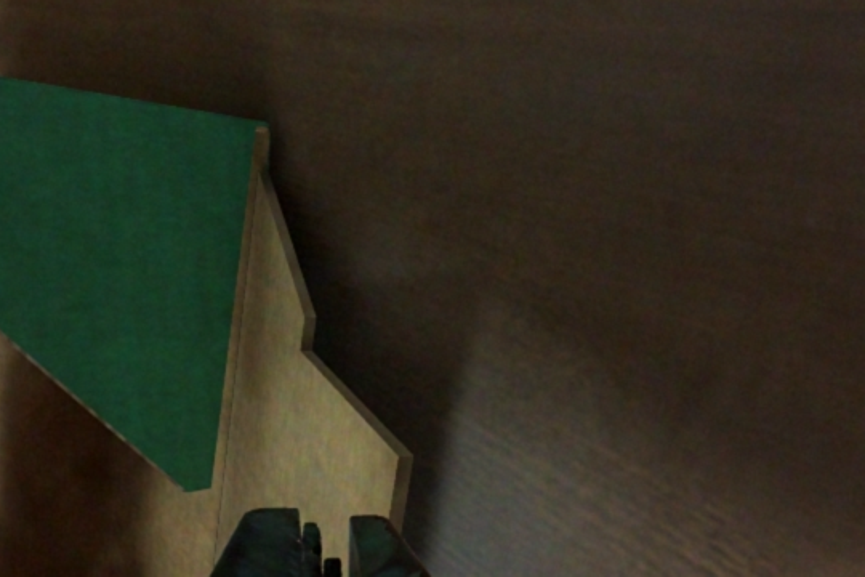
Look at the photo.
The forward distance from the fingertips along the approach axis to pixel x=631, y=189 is 0.039m.
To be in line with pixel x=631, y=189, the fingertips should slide 0.049m to the right.
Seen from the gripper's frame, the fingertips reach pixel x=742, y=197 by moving 0.059m to the right, 0.038m up and 0.027m forward.
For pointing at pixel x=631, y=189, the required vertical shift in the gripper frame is up.
